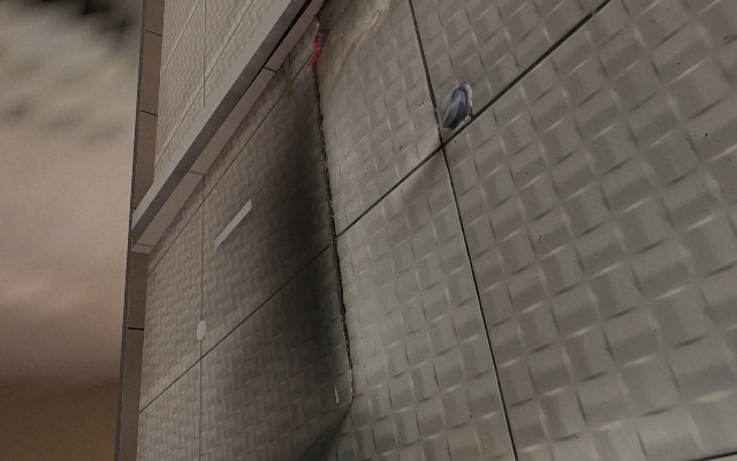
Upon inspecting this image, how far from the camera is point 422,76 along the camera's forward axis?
0.702 m

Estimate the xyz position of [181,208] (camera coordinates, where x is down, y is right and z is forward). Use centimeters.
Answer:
(-5.4, -45.1, 143.0)

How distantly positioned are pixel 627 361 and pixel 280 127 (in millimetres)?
740

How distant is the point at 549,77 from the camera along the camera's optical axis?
53.6 cm

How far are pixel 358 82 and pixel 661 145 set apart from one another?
47.6 centimetres

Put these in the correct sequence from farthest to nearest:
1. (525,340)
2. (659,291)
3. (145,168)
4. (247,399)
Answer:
1. (145,168)
2. (247,399)
3. (525,340)
4. (659,291)

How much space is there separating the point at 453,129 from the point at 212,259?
2.282ft

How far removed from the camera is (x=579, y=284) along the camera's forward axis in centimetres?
46.8

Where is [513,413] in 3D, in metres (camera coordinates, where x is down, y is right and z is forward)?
(0.153, 0.121, 0.497)

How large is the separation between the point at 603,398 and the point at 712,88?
23.1 centimetres

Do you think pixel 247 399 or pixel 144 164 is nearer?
pixel 247 399

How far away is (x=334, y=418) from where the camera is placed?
2.346 feet

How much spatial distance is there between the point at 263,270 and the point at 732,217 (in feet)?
2.355

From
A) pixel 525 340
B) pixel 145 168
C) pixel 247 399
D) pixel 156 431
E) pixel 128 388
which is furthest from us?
pixel 145 168

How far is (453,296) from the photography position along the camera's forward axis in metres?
0.585

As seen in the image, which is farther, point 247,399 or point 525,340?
point 247,399

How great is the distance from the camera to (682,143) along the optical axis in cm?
42.1

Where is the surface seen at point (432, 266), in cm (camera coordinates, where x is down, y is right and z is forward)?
(3.8, 6.7, 62.0)

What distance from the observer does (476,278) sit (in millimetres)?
564

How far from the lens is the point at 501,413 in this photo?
50.7 centimetres

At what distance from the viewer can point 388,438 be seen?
2.049ft

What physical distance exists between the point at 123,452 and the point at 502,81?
47.20 inches
